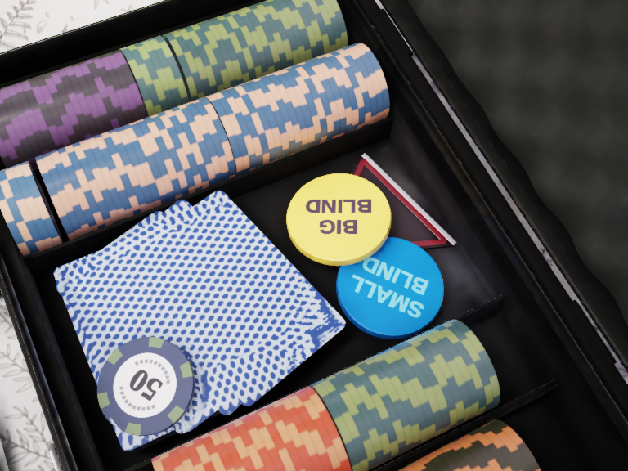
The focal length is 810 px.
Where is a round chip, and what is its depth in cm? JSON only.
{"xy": [148, 379], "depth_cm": 32.7}
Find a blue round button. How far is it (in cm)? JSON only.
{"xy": [411, 277], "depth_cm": 37.1}
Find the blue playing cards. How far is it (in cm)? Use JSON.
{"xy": [111, 290], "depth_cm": 34.6}
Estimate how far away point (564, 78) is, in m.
0.34
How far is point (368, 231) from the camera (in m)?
0.37
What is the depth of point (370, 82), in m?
0.38
